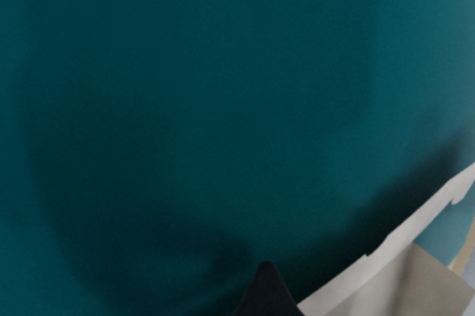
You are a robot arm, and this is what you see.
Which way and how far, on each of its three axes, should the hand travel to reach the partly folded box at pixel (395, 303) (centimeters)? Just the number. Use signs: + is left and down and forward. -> -12.1, 14.3, 8.7
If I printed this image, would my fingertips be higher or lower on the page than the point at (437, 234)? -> lower
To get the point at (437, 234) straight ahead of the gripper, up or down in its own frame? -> down
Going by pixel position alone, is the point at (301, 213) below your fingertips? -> no
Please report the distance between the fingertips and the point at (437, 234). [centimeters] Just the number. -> 21.1
